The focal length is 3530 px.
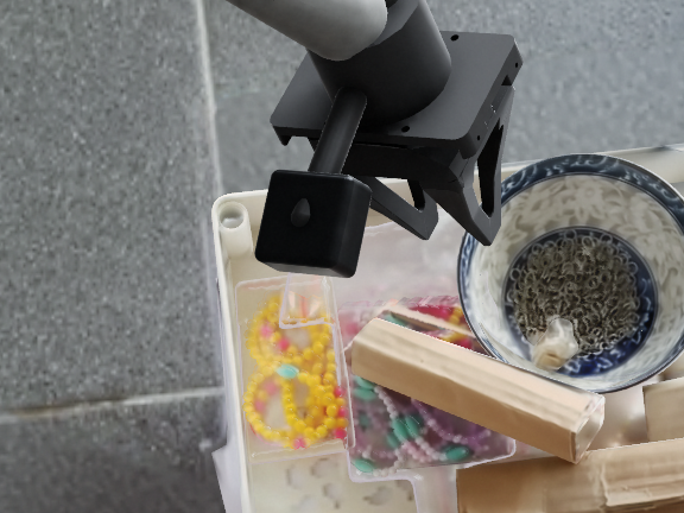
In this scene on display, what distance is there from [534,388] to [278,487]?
14.4 cm

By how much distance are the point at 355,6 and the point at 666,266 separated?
9.49 inches

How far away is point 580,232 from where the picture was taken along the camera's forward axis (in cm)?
169.0

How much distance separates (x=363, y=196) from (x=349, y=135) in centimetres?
3.0

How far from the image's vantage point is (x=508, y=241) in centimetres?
168.0

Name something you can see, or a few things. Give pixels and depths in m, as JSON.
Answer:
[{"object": "brown cardboard block", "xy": [558, 405], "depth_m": 1.603}]

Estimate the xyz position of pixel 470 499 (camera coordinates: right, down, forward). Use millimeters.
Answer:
(59, 112, 1625)

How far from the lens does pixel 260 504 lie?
1673mm

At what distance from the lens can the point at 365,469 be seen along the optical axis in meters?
1.658

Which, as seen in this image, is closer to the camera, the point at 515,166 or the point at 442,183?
the point at 442,183

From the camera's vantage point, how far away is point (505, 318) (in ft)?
5.496

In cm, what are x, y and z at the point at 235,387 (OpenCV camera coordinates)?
(-5.0, 6.1, 164.7)

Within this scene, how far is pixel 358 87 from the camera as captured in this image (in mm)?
1546

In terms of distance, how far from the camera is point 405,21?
153.3cm

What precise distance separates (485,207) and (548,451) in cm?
11.6

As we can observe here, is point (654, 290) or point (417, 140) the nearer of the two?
point (417, 140)

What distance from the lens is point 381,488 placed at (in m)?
1.673
